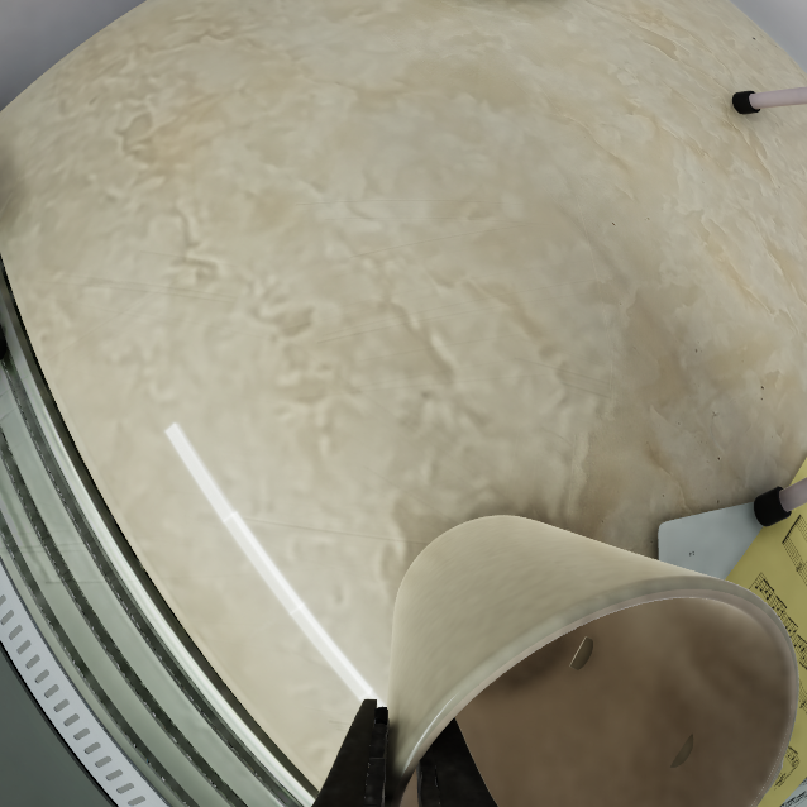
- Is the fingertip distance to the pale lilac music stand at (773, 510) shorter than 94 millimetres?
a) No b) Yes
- a
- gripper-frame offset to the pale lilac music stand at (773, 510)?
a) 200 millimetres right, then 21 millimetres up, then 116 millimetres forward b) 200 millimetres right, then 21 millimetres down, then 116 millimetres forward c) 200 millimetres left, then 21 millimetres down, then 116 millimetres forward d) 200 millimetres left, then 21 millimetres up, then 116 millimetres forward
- b
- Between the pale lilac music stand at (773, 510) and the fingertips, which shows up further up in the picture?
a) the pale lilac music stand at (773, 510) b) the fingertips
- a
